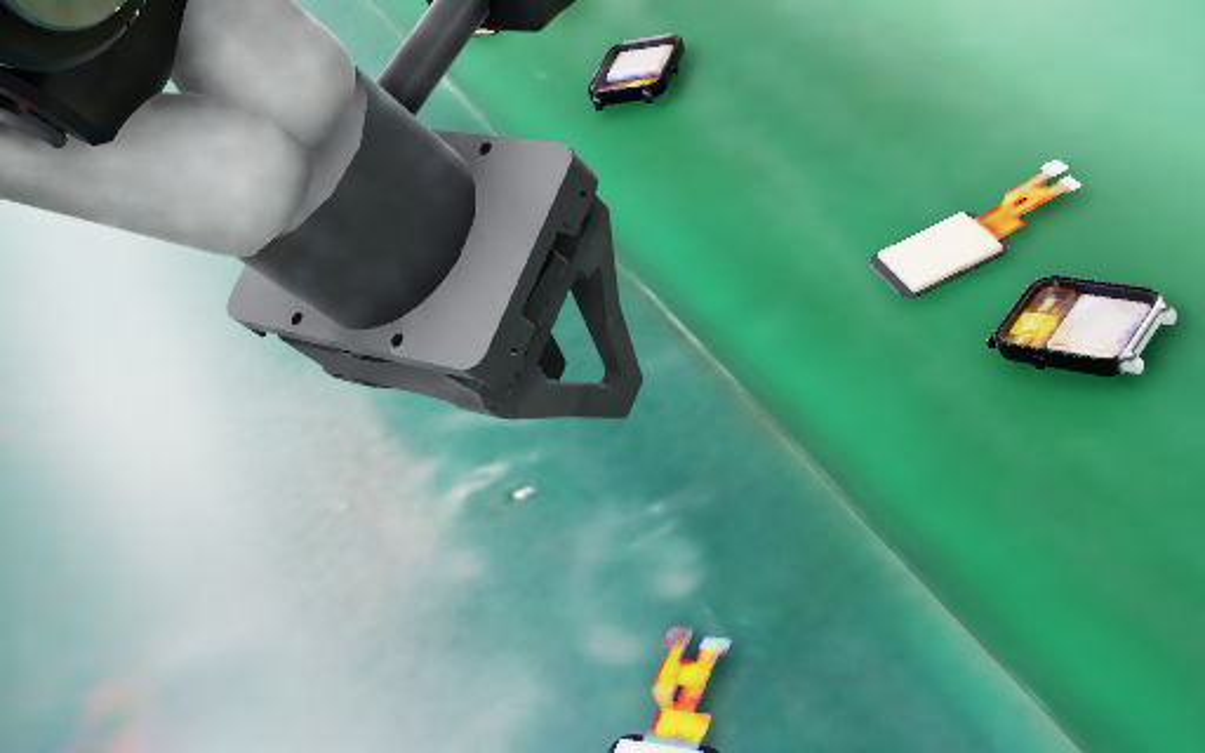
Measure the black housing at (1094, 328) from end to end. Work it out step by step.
Actual size ≈ 4.7 cm
Edge pixels: (1005, 316), (1152, 336)
Apparent size = √((1152 - 1005)² + (336 - 316)²) = 148 px
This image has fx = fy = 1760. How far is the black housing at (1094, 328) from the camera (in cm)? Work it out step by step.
Depth = focal length · actual size / apparent size = 1760 · 4.7 / 148 = 55.9 cm
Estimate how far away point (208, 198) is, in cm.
41.1
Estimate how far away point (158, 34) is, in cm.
40.9
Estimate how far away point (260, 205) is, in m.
0.415
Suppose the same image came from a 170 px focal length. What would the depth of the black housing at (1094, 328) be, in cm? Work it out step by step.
Depth = focal length · actual size / apparent size = 170 · 4.7 / 148 = 5.4 cm
